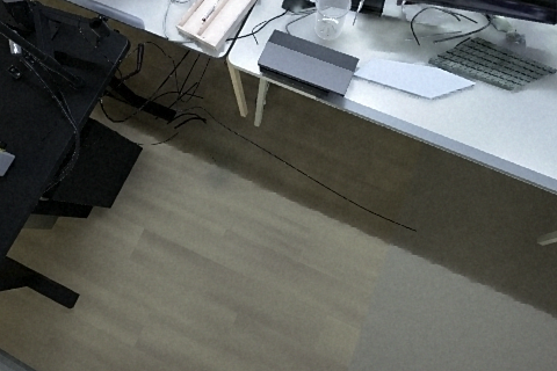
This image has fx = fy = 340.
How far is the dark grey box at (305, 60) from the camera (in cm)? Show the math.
Actual size ~ 30.0 cm
Edge pixels: (265, 46), (351, 77)
Apparent size = sqrt((351 - 265)**2 + (77 - 46)**2) = 91 px
Depth = focal length * actual size / apparent size = 340 * 30.0 / 91 = 112.1 cm
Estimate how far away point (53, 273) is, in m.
1.714
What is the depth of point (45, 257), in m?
1.735
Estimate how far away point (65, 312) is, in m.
1.662
